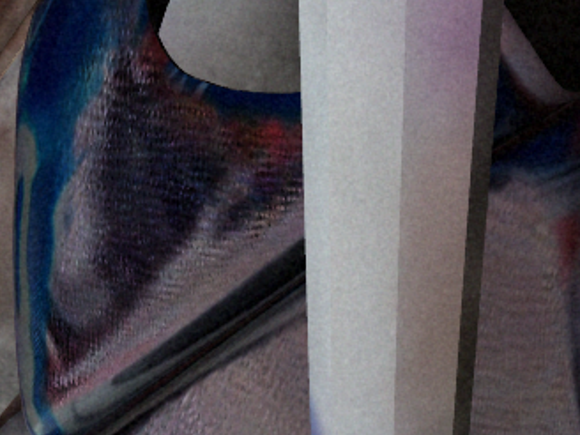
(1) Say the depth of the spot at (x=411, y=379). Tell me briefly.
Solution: Depth: 0.064 m.
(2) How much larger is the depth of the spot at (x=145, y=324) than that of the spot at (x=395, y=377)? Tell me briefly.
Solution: Just about 0.205 m.
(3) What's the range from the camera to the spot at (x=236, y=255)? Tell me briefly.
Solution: 0.255 m or so.
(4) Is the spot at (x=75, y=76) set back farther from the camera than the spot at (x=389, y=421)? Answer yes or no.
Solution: yes
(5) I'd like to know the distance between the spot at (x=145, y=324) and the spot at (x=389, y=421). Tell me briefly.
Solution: Close to 0.208 m.
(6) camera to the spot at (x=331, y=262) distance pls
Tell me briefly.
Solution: Roughly 0.061 m.
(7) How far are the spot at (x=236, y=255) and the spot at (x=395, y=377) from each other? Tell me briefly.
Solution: Approximately 0.192 m.
